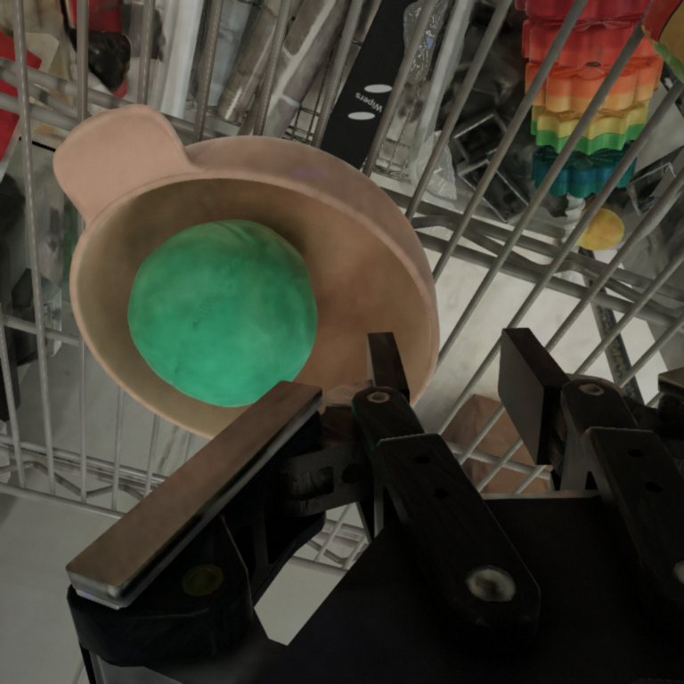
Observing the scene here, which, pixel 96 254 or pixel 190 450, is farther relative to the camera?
pixel 190 450

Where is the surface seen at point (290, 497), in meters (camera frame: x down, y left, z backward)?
(0.032, 0.011, -0.121)

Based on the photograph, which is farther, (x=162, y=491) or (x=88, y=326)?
(x=88, y=326)

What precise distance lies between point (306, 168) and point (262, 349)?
0.057 metres

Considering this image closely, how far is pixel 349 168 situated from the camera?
0.171 meters

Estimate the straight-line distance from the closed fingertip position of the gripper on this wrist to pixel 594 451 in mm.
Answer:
75

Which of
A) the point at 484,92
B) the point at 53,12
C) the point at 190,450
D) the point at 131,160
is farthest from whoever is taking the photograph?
the point at 484,92

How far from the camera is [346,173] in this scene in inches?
6.56

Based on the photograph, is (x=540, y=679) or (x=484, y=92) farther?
(x=484, y=92)

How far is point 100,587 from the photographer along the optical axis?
74 millimetres

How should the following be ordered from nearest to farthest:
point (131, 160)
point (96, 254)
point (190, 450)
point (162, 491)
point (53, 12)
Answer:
point (162, 491) < point (131, 160) < point (96, 254) < point (190, 450) < point (53, 12)

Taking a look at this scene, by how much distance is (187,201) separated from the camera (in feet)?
0.704

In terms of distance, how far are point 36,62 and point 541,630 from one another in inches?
19.77

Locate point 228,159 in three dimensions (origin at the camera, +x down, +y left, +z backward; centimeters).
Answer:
(-4.8, 3.0, -15.5)

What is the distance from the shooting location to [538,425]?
0.137m

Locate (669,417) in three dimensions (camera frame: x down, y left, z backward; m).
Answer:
(0.015, -0.066, -0.118)

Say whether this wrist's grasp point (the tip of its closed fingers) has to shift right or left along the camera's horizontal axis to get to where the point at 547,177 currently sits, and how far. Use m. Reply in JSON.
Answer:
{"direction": "right", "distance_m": 0.040}

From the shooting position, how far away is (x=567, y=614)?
2.94 inches

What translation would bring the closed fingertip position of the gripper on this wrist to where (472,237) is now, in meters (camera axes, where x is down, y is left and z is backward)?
(-0.048, -0.023, -0.068)

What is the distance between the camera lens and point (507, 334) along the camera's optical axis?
0.528ft

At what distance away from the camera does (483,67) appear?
616 mm

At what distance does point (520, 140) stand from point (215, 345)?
1.907ft

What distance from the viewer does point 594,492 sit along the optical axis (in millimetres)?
99

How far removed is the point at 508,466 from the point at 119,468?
23.0cm

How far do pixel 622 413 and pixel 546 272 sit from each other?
12.3 cm

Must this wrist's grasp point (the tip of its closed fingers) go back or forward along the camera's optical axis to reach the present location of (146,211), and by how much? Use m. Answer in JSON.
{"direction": "forward", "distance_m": 0.034}
